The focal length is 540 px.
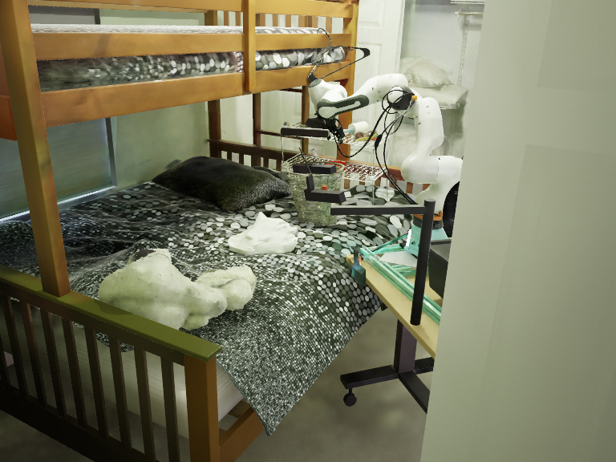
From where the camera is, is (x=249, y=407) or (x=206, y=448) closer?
(x=206, y=448)

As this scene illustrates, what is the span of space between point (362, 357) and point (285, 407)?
4.281ft

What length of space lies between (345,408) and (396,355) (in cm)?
35.4

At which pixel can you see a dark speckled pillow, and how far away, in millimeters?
[197, 180], 2898 millimeters

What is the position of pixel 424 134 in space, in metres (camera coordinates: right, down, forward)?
(0.459, -0.380, 2.104)

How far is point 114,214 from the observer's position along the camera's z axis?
2693mm

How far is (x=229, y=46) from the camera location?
2.08 m

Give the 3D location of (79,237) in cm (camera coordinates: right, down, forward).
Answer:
(-101.5, 3.0, 237.5)

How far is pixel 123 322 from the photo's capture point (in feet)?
4.78

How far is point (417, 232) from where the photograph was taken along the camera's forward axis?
216.3 cm

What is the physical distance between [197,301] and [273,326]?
0.32 metres

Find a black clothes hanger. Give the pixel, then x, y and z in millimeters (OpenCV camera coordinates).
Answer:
(367, 53), at (313, -929, 2801)

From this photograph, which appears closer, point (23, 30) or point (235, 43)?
point (23, 30)

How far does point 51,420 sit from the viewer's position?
6.030 feet

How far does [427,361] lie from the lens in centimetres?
260.0

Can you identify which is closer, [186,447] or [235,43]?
[235,43]

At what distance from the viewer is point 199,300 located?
1605mm

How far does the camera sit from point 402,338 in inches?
95.77

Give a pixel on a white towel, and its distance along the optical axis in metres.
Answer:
(270, 239), 2.246 metres

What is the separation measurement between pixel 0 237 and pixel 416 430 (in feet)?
6.56

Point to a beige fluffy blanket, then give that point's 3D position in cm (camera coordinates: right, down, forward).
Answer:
(132, 284), at (-50.0, 15.2, 152.7)
